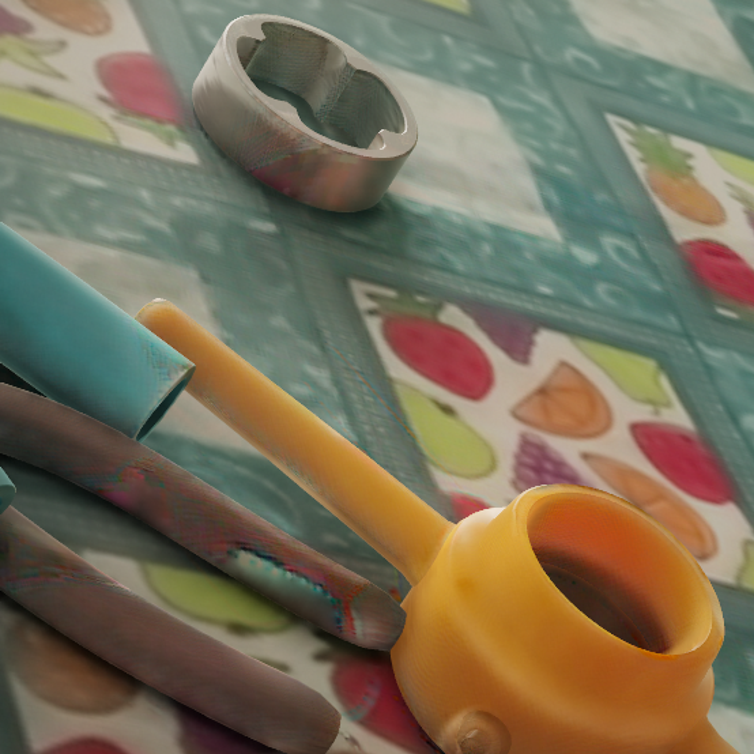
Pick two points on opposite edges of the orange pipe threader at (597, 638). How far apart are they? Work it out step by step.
Real size ≈ 6.2 cm
Edge pixels: (443, 751), (699, 565)
Size in the image = sqrt((699 - 443)^2 + (751 - 565)^2) = 316 px
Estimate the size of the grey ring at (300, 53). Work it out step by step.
Real size ≈ 4.9 cm
Edge pixels: (209, 54), (398, 172)
Size in the image = sqrt((398 - 209)^2 + (172 - 54)^2) = 223 px
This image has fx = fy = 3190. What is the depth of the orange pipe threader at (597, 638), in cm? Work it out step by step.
Distance = focal length * real size / size in the image = 3190 * 6.2 / 316 = 62.6 cm
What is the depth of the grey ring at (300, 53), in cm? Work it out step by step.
Distance = focal length * real size / size in the image = 3190 * 4.9 / 223 = 70.1 cm
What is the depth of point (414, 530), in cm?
59.6
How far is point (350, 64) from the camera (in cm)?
72.4
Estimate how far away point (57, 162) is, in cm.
66.0
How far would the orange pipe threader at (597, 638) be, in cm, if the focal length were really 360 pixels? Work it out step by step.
Distance = focal length * real size / size in the image = 360 * 6.2 / 316 = 7.1 cm
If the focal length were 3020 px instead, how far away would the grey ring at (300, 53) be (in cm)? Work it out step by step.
Distance = focal length * real size / size in the image = 3020 * 4.9 / 223 = 66.4 cm
